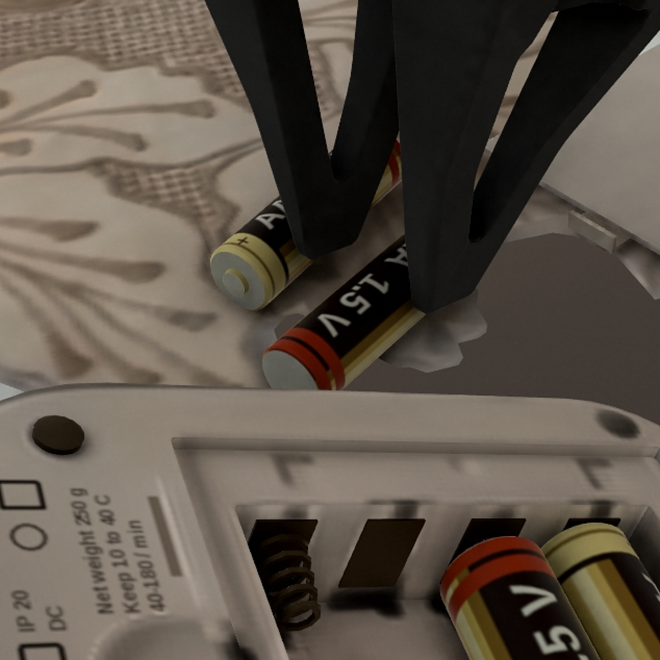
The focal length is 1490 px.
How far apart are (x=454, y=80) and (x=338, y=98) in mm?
119

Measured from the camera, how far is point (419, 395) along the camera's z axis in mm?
201

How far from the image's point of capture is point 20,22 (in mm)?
371

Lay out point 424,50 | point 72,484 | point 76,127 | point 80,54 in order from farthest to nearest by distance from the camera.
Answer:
point 80,54, point 76,127, point 424,50, point 72,484

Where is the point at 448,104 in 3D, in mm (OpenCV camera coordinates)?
(18, -34, 226)

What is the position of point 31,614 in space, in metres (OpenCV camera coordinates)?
(-0.030, 0.029, 0.149)

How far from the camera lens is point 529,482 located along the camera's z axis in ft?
0.641

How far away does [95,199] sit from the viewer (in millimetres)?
314

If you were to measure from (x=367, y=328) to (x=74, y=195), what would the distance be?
8.5 cm

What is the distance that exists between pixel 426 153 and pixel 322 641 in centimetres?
8.6

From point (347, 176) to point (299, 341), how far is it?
3.8 centimetres

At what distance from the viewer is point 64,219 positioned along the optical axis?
30.9cm

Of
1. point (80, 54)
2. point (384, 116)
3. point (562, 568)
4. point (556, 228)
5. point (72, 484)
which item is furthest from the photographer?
point (80, 54)

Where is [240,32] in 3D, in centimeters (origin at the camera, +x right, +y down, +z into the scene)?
(-1.5, -5.0, 24.8)

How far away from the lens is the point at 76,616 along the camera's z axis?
0.495 feet

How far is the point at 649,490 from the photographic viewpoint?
0.202 metres

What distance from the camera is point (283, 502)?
17.7 centimetres

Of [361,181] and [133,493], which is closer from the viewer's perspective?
[133,493]

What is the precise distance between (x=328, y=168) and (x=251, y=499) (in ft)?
0.354

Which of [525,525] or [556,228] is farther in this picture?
[556,228]

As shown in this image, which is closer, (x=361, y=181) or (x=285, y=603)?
(x=285, y=603)

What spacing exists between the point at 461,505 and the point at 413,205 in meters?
0.075

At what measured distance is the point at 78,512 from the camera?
0.534 ft
